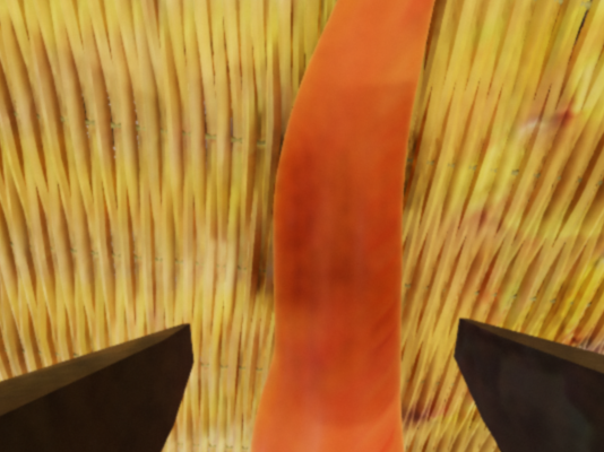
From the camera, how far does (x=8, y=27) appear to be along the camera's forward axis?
7.1 centimetres

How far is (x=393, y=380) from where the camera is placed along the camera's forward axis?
2.81 inches

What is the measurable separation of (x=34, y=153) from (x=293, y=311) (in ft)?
0.24

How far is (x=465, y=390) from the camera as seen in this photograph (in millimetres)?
110

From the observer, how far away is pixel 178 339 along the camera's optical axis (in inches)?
2.62

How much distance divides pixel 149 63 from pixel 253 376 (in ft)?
0.30

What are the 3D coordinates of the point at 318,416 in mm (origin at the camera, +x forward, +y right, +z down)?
(68, 3, 40)

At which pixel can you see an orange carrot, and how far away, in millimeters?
[328,354], 65 millimeters

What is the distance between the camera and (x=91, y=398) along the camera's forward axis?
0.137 ft

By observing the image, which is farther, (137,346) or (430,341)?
(430,341)

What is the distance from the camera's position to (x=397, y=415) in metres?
0.08

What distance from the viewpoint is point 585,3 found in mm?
69

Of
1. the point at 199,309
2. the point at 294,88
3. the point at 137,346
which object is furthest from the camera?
the point at 199,309

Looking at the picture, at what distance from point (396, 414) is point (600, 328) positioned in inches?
2.89

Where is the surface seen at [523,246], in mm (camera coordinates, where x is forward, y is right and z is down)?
(89, 60, 6)

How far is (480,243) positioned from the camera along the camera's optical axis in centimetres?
8.9

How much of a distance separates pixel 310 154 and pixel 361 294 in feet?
0.09

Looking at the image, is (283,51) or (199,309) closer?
(283,51)
